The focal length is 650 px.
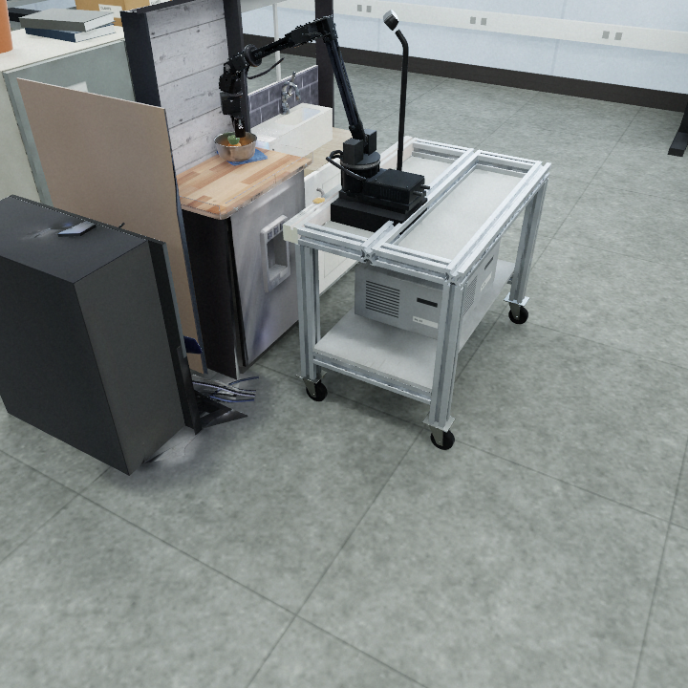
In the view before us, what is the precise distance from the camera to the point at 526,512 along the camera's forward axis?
4.838 ft

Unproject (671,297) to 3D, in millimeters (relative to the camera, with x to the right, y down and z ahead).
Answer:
(1093, -155, 2186)

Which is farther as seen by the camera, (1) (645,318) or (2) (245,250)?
(1) (645,318)

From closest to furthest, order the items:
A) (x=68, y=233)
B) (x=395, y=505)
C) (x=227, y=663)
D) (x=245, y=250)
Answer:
(x=227, y=663) → (x=68, y=233) → (x=395, y=505) → (x=245, y=250)

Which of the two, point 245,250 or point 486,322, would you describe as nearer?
point 245,250

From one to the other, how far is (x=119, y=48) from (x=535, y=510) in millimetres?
1853

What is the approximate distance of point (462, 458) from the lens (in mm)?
1607

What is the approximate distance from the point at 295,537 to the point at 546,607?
0.53m

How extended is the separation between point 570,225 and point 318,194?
1.18 metres

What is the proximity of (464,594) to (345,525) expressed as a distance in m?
0.29

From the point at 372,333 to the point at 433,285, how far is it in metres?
0.21

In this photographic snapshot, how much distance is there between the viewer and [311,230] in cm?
145.7

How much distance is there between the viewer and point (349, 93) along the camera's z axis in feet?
4.77

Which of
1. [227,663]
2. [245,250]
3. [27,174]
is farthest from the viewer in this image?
[27,174]

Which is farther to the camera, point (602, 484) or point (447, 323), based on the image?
point (602, 484)

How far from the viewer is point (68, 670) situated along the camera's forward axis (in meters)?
1.19

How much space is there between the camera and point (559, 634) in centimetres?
124.4

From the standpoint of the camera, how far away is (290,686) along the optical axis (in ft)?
3.83

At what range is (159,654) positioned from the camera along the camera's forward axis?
3.979 feet

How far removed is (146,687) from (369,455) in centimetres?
70.0

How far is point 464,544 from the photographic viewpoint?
140.7 cm

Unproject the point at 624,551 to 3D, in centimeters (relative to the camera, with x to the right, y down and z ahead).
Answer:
(59.8, 44.3, 139.2)

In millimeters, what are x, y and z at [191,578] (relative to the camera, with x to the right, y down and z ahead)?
(-313, 482, 1339)
